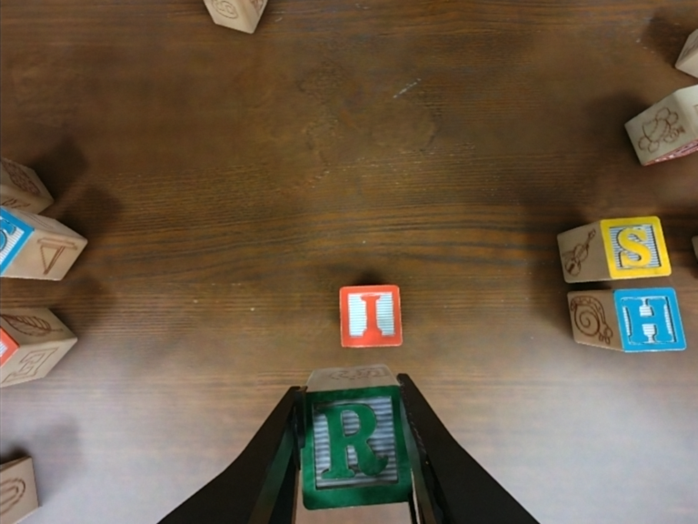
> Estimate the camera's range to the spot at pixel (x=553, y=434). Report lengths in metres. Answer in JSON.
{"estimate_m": 0.152}
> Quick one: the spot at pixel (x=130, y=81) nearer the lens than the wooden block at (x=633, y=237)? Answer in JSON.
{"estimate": false}
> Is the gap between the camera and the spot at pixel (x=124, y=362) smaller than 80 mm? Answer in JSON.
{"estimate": false}
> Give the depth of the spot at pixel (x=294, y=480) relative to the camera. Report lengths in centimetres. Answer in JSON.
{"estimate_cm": 7.4}
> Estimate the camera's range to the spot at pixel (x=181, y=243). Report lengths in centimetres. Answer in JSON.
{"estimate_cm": 17.2}
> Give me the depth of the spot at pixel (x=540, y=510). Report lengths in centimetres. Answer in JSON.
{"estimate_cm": 14.7}
